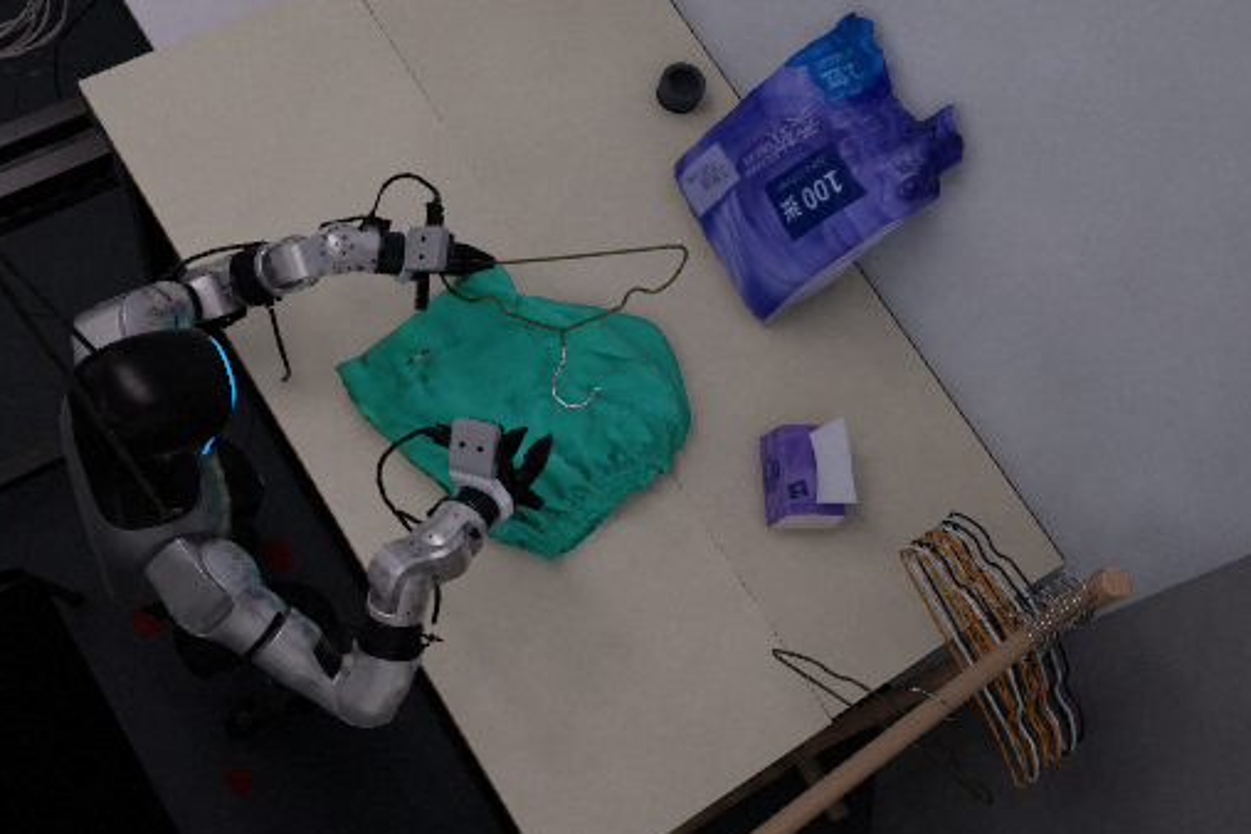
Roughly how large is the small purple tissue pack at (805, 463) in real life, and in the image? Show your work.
Actual size ~ 13.1 cm
Endpoints: (800, 424), (813, 527)
Size in pixels = sqrt((813 - 800)**2 + (527 - 424)**2) = 104 px
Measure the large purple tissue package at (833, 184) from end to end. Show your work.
Actual size ~ 24.9 cm
Endpoints: (755, 86), (878, 241)
Size in pixels = sqrt((878 - 755)**2 + (241 - 86)**2) = 198 px
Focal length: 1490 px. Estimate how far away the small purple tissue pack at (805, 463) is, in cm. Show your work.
Distance = focal length * actual size / size in pixels = 1490 * 13.1 / 104 = 187.7 cm
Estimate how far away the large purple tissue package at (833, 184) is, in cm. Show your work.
Distance = focal length * actual size / size in pixels = 1490 * 24.9 / 198 = 187.4 cm
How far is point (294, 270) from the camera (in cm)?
161.1
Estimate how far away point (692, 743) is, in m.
1.781
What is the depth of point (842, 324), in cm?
201.1
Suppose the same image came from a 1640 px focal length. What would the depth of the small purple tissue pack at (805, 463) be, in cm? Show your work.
Distance = focal length * actual size / size in pixels = 1640 * 13.1 / 104 = 206.6 cm
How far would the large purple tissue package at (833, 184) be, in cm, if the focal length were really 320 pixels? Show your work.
Distance = focal length * actual size / size in pixels = 320 * 24.9 / 198 = 40.2 cm
